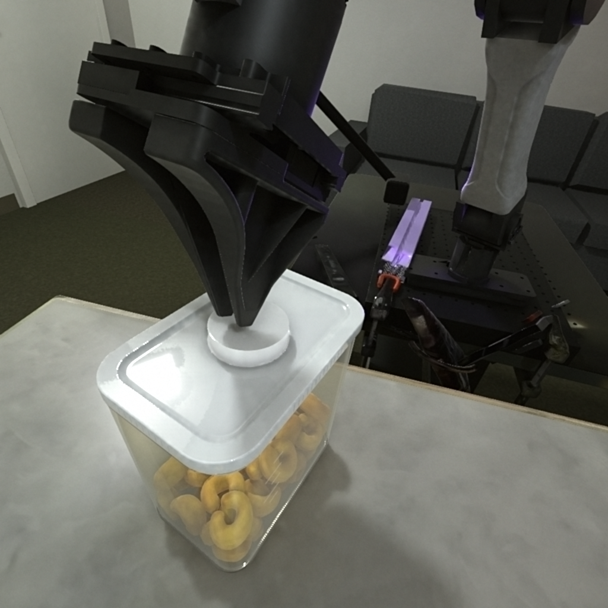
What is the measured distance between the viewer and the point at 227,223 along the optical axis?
14.0 centimetres

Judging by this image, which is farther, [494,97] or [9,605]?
[494,97]

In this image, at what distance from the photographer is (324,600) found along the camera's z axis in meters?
0.252

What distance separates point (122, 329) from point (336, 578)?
1.174ft

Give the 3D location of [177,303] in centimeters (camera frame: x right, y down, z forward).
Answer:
(-60.2, -0.1, 170.5)

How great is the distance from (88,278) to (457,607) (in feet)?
6.519

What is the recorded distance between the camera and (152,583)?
252 millimetres

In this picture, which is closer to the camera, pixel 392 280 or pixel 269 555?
pixel 269 555

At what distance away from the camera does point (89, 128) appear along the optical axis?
4.71 inches

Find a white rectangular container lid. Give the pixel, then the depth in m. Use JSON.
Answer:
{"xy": [219, 402], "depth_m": 0.186}

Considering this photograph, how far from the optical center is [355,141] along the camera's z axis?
719 millimetres

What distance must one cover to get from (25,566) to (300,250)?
29.5 cm

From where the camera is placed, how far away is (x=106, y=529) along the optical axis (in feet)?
0.904

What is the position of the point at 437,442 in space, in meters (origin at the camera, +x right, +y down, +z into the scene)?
(0.134, 0.139, 0.360)

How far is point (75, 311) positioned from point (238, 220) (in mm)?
437

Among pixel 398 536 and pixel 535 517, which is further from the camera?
pixel 535 517

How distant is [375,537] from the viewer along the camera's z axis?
28.7 centimetres

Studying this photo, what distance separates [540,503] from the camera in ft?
1.046
